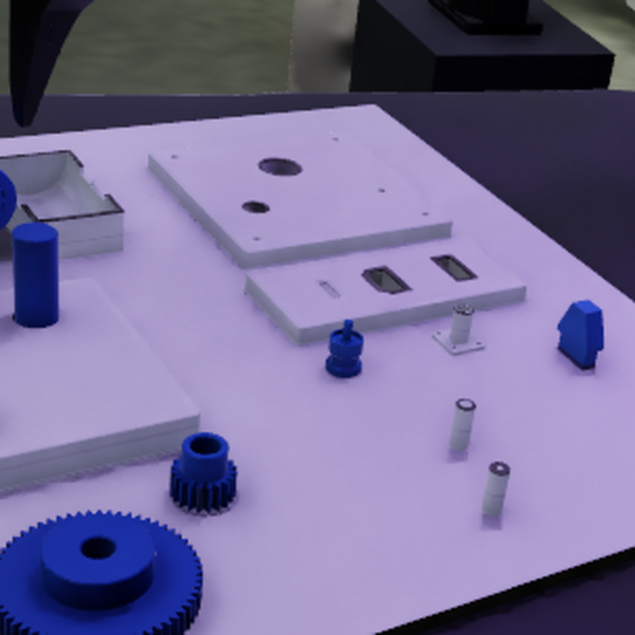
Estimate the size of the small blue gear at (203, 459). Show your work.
True span ~ 2.6 cm
Edge pixels: (203, 432), (203, 509)
Span in the image = 509 - 432 = 77 px
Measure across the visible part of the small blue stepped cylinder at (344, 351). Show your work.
True span ~ 2.4 cm
Edge pixels: (342, 378), (348, 319)
Span in the image = sqrt((348 - 342)**2 + (378 - 319)**2) = 59 px
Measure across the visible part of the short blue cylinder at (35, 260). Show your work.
True span ~ 4.0 cm
Edge pixels: (35, 221), (35, 327)
Span in the image = 327 - 221 = 106 px
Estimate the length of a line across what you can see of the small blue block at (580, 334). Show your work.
True span ~ 2.9 cm
Edge pixels: (580, 300), (580, 367)
Span in the image = 367 - 300 = 67 px
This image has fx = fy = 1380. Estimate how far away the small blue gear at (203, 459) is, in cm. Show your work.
Depth = focal length * true span / span in the image = 1380 * 2.6 / 77 = 46.6 cm
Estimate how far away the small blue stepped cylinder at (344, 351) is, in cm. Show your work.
Depth = focal length * true span / span in the image = 1380 * 2.4 / 59 = 56.1 cm
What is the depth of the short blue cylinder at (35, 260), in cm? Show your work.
Depth = focal length * true span / span in the image = 1380 * 4.0 / 106 = 52.1 cm
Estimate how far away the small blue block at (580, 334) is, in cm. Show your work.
Depth = focal length * true span / span in the image = 1380 * 2.9 / 67 = 59.7 cm
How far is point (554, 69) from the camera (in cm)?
96.3
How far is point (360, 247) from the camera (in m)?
0.64
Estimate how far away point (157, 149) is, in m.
0.70
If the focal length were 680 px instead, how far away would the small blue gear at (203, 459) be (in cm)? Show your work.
Depth = focal length * true span / span in the image = 680 * 2.6 / 77 = 23.0 cm
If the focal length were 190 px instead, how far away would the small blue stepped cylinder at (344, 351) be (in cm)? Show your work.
Depth = focal length * true span / span in the image = 190 * 2.4 / 59 = 7.7 cm
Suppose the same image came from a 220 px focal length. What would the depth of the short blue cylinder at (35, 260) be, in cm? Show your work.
Depth = focal length * true span / span in the image = 220 * 4.0 / 106 = 8.3 cm
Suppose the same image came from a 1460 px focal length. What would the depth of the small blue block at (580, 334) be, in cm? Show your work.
Depth = focal length * true span / span in the image = 1460 * 2.9 / 67 = 63.2 cm
